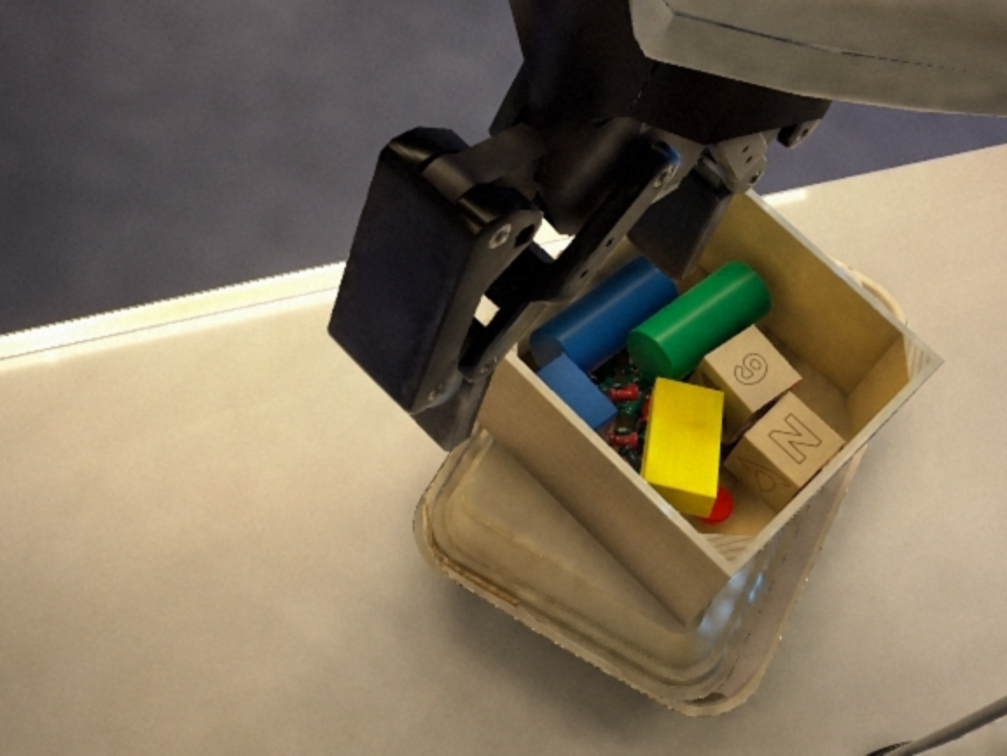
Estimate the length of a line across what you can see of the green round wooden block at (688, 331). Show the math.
Real span ~ 6.2 cm
Opposite edges: (636, 369), (761, 280)
Span in pixels = sqrt((761 - 636)**2 + (369 - 280)**2) = 153 px
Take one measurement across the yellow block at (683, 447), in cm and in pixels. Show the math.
Real span ~ 2.9 cm
Opposite edges: (645, 443), (719, 452)
Span in pixels = sqrt((719 - 645)**2 + (452 - 443)**2) = 75 px
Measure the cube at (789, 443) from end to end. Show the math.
Real span ~ 4.0 cm
Opposite edges: (748, 487), (816, 416)
Span in pixels = sqrt((816 - 748)**2 + (487 - 416)**2) = 98 px
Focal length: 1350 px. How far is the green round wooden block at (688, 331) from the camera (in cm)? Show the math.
Distance = focal length * real span / span in pixels = 1350 * 6.2 / 153 = 54.7 cm
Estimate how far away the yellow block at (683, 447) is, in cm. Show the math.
Distance = focal length * real span / span in pixels = 1350 * 2.9 / 75 = 52.2 cm
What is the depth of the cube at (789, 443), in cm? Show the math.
Distance = focal length * real span / span in pixels = 1350 * 4.0 / 98 = 55.1 cm
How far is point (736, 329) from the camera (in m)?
0.55
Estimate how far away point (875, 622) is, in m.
0.61
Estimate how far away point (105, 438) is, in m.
0.59
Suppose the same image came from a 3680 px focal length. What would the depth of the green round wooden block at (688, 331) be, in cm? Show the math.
Distance = focal length * real span / span in pixels = 3680 * 6.2 / 153 = 149.1 cm
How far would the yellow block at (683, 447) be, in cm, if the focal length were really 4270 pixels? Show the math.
Distance = focal length * real span / span in pixels = 4270 * 2.9 / 75 = 165.1 cm
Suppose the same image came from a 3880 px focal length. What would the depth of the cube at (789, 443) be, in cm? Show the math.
Distance = focal length * real span / span in pixels = 3880 * 4.0 / 98 = 158.4 cm
